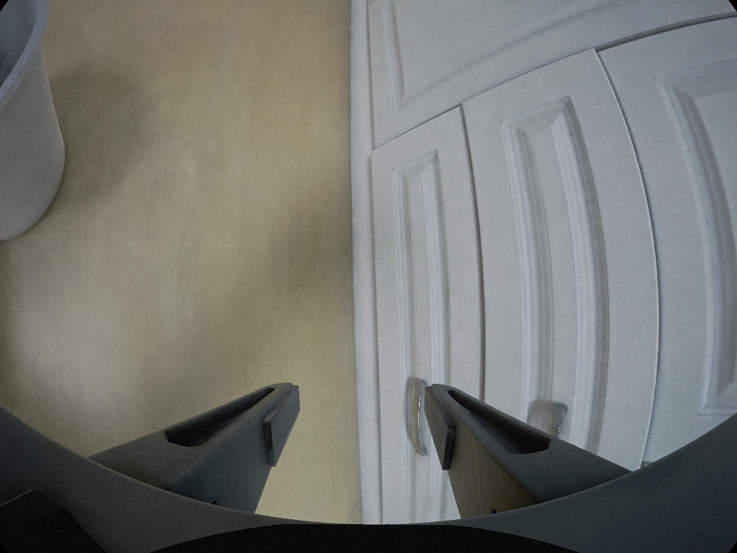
**Question:** Where along the depth axis is the cabinet drawer at x=561, y=295, counting from the camera in cm? Answer in a sentence.
**Answer:** That's 24.8 cm.

**Question:** What's the distance from my viewpoint to the spot at x=195, y=41 in cm? Tell me briefly.
**Answer:** Roughly 36.8 cm.

**Question:** How far away from the viewer does the spot at x=602, y=223 sit in cm? Answer in a sentence.
**Answer:** It's roughly 21.6 cm from the lens.

**Question:** the depth at the spot at x=300, y=293 in cm? Answer in a sentence.
**Answer:** It's 47.5 cm away.

**Question:** So is the spot at x=219, y=379 further from the camera than 80 cm, would you say? Yes or no?
**Answer:** no

**Question:** Measure how much further back the spot at x=486, y=377 is relative to the spot at x=469, y=424. Answer in cm. Tell me briefly.
**Answer:** Roughly 25.2 cm farther from the camera.

**Question:** Estimate the camera's range to the spot at x=308, y=246. Answer in cm. Tell me briefly.
**Answer:** Depth: 49.0 cm.

